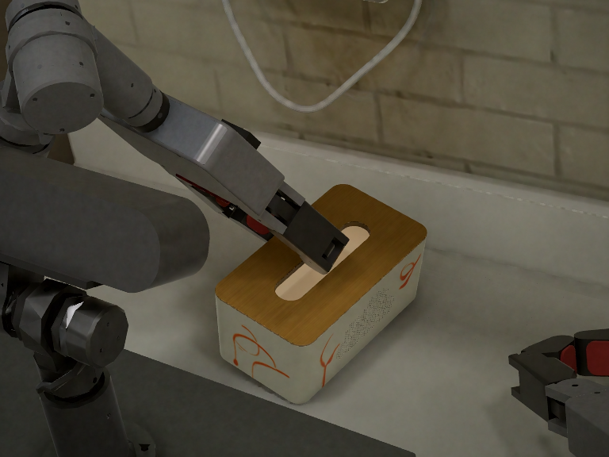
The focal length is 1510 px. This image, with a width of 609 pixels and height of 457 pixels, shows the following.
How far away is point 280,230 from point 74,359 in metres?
0.650

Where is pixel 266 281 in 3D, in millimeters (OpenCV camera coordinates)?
(-39, 54, 1547)

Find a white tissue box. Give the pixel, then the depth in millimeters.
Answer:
(254, 342), 1534 millimeters

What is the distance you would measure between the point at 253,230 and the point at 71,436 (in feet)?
2.566

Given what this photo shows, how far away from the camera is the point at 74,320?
76.7 centimetres

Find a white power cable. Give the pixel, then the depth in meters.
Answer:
(247,55), 1.580 meters

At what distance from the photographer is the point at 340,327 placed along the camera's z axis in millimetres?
1530

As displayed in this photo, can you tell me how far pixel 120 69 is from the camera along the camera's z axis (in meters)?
1.297

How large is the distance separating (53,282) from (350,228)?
925 millimetres

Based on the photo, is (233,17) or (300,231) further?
(233,17)

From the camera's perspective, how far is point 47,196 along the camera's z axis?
29.75 inches

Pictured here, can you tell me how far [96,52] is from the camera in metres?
1.226

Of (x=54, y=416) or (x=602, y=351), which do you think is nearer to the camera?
(x=54, y=416)

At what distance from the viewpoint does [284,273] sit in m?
1.556

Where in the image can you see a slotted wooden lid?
(335, 293)

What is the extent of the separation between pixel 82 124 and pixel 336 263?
21.54 inches

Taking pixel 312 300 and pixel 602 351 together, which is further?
pixel 312 300

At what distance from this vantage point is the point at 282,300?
60.17 inches

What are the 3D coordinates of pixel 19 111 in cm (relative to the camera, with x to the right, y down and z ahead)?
(-23.7, -9.7, 125.5)

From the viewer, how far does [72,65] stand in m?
1.181
